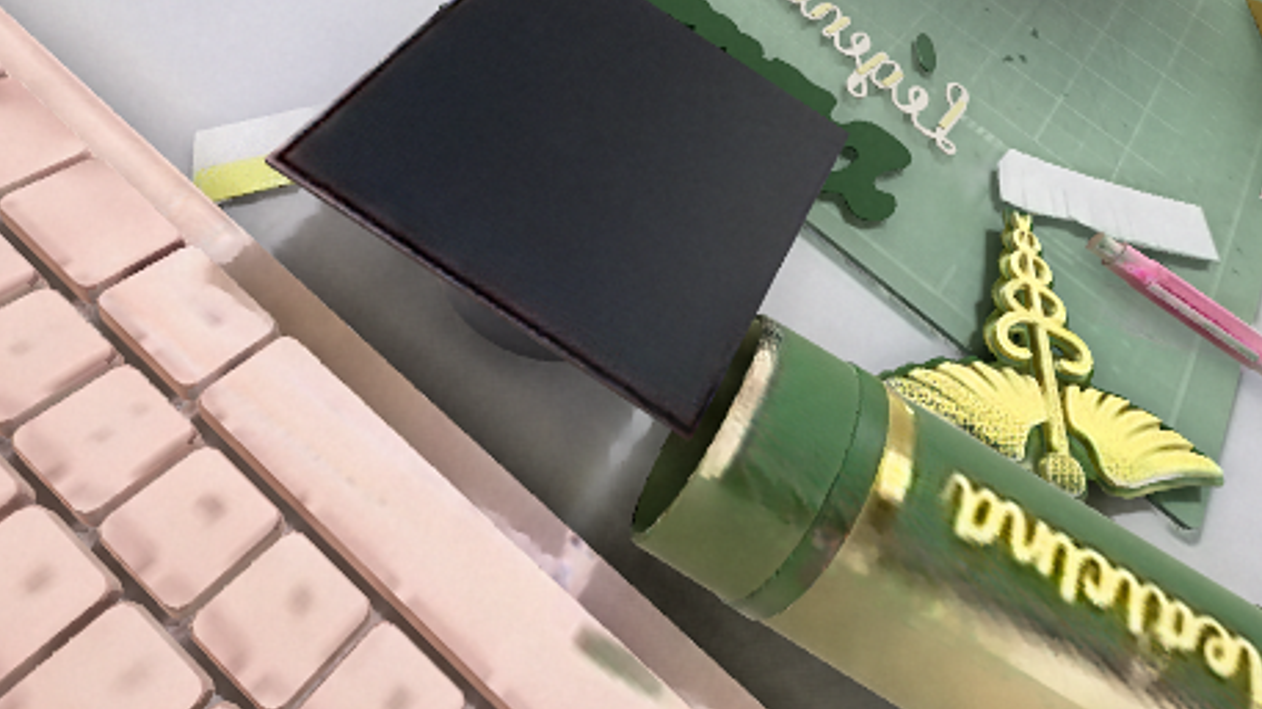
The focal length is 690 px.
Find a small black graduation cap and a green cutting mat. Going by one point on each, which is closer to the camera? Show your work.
Small black graduation cap: pixel (642, 169), depth ≈ 12.4 cm
Green cutting mat: pixel (1083, 62), depth ≈ 23.7 cm
Comparison: 12.4 < 23.7
Closer to the camera: small black graduation cap
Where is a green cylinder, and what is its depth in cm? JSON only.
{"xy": [904, 503], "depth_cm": 9.8}
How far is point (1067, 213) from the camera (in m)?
0.194
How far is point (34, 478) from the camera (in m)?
0.098
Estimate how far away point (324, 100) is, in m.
0.161
